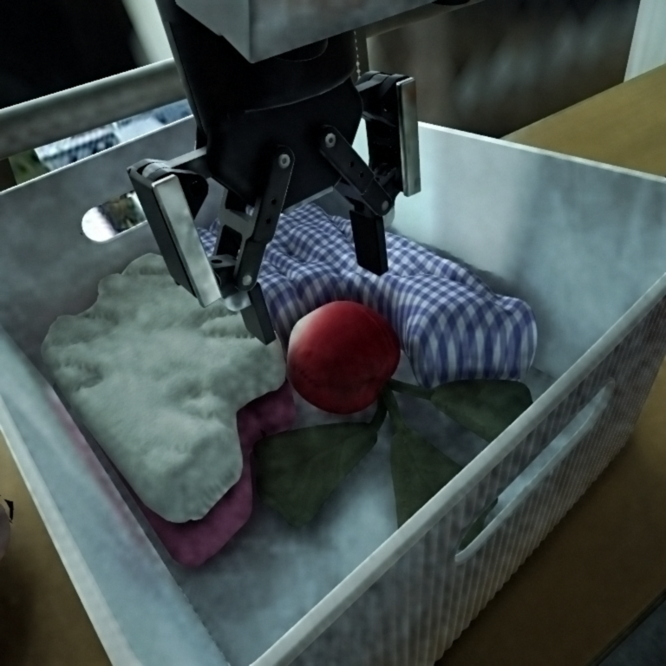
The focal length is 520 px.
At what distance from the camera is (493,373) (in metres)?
0.349

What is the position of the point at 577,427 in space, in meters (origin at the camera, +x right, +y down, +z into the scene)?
(0.157, 0.061, 0.335)

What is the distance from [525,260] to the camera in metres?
0.332

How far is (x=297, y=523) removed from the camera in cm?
29.8

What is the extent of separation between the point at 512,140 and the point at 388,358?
18.93 inches

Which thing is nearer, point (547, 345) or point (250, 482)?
point (250, 482)

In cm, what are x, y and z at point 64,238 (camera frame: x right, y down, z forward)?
(-21.0, -7.4, 40.7)

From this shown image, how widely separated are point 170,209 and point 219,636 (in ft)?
0.717

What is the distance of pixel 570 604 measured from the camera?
0.264m

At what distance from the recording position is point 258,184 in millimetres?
232

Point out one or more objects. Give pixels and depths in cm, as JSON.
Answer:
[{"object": "white towel", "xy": [162, 403], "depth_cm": 29.9}, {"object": "plush radish toy", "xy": [347, 339], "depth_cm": 31.8}]

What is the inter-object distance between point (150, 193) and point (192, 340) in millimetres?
143

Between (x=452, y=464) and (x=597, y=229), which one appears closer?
(x=597, y=229)

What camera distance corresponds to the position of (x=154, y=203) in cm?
20.7

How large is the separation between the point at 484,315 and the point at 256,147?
0.174m

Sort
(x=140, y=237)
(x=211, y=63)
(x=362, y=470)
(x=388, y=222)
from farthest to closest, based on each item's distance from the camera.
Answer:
1. (x=140, y=237)
2. (x=362, y=470)
3. (x=388, y=222)
4. (x=211, y=63)

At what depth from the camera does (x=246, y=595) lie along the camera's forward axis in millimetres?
287

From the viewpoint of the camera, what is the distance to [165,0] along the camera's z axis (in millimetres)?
186
